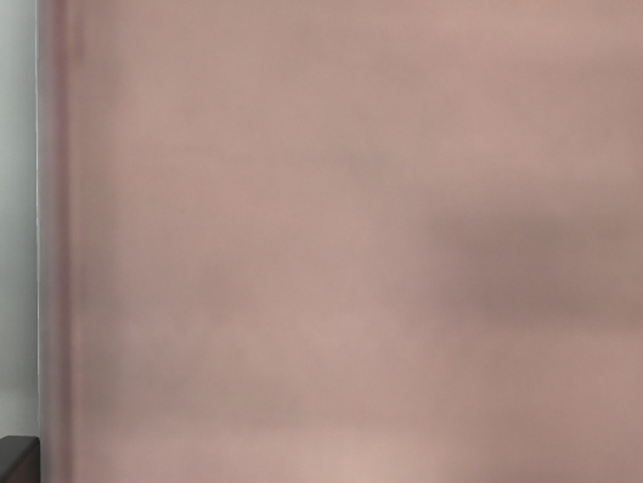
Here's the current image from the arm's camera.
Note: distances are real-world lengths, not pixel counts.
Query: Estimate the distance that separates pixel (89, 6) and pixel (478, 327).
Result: 5.2 cm
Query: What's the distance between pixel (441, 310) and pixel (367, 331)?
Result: 0.8 cm
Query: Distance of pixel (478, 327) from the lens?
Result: 10.2 cm
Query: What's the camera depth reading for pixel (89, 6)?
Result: 9.7 cm
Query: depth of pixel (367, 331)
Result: 10.2 cm
